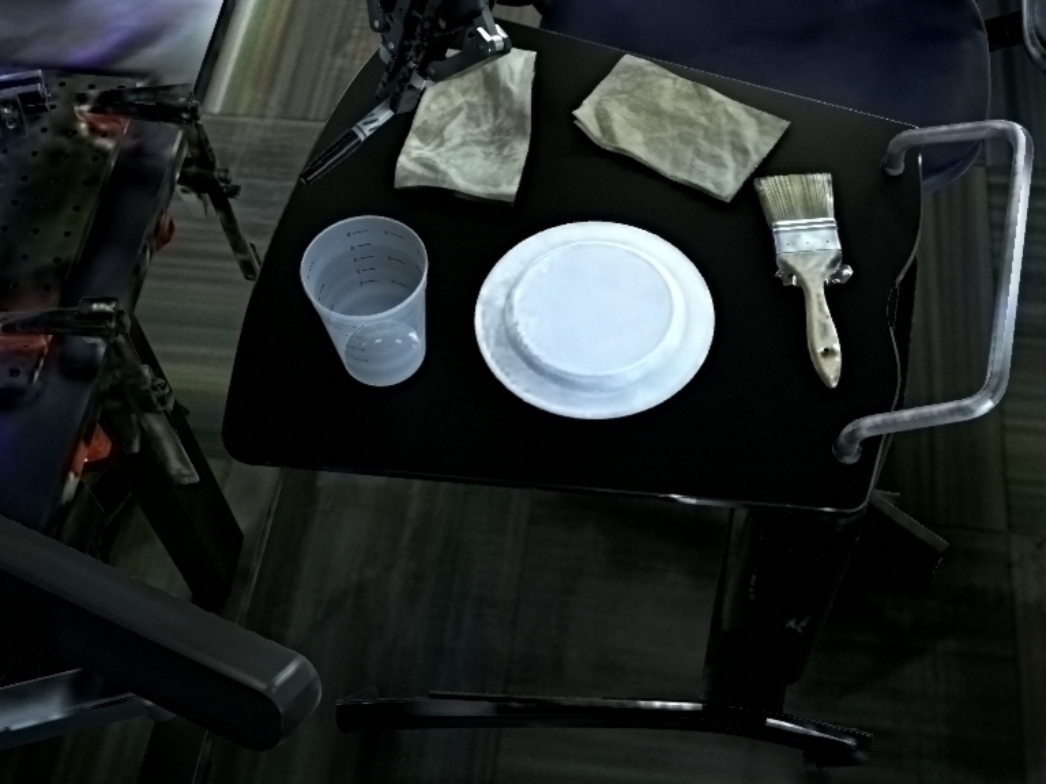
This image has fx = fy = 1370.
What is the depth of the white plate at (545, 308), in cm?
108.5
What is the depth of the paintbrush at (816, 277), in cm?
111.9
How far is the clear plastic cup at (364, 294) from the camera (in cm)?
108.3
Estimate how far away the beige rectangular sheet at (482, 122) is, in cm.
122.9
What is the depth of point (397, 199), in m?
1.172
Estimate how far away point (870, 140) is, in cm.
118.4
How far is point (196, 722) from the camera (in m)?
0.526
